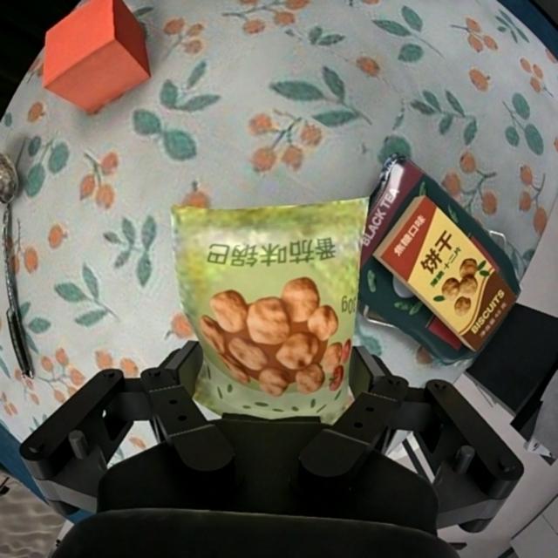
Does the camera see the orange red cube at (x=109, y=62) at a greater distance than the silver ladle at (x=7, y=187)?
No.
What's the distance to point (x=447, y=248) from the camera position (cm)?
About 16.9 centimetres.
what depth is the green yellow snack bag at (x=253, y=340) at
I need it in cm.
About 11.4 centimetres.
I want to know how far point (x=433, y=279) is from the camera. I need it in cm.
About 17.3 centimetres.
